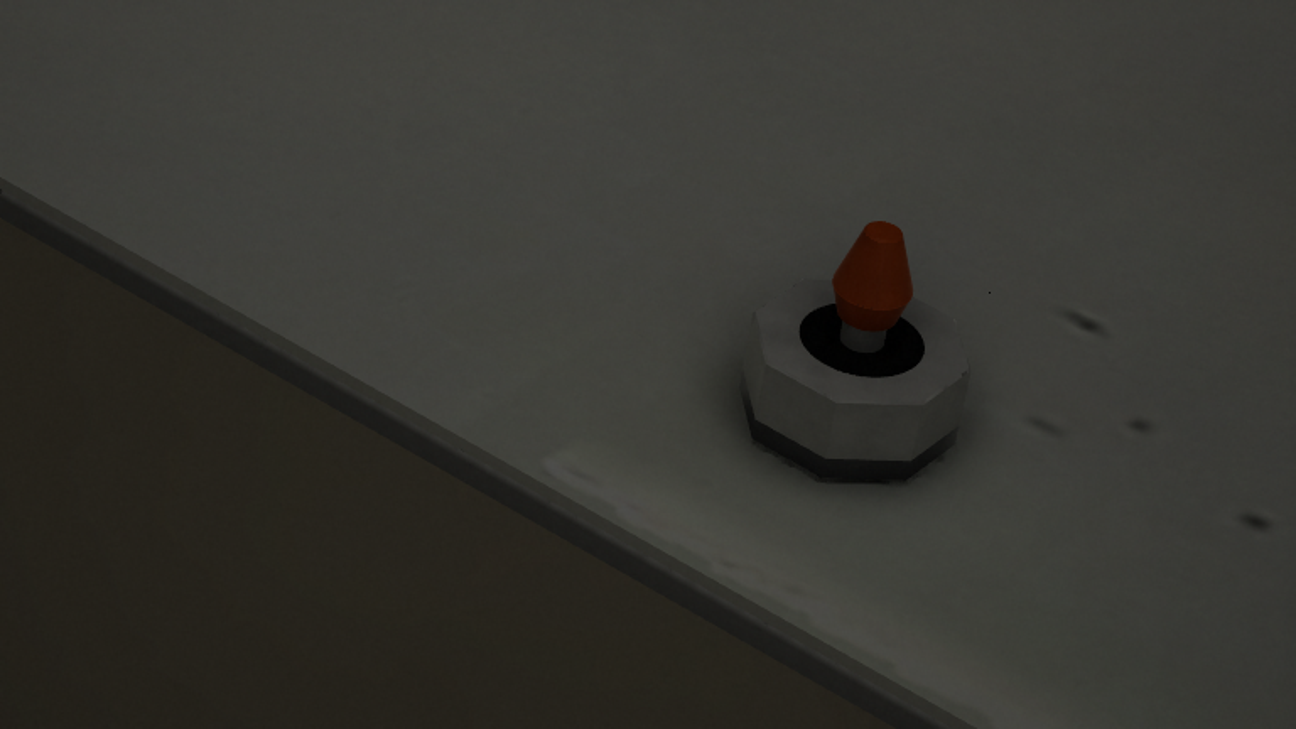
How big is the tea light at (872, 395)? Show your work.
Physical size ≈ 3.1 cm
Opposite edges: (791, 287), (925, 465)
Apparent size = sqrt((925 - 791)^2 + (465 - 287)^2) = 223 px
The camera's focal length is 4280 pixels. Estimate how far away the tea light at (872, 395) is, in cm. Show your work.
Distance from the camera = focal length * physical size / apparent size = 4280 * 3.1 / 223 = 59.5 cm
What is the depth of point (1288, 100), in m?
0.664
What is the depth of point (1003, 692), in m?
0.537
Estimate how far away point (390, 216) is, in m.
0.605
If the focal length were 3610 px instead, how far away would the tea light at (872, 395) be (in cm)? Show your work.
Distance from the camera = focal length * physical size / apparent size = 3610 * 3.1 / 223 = 50.2 cm
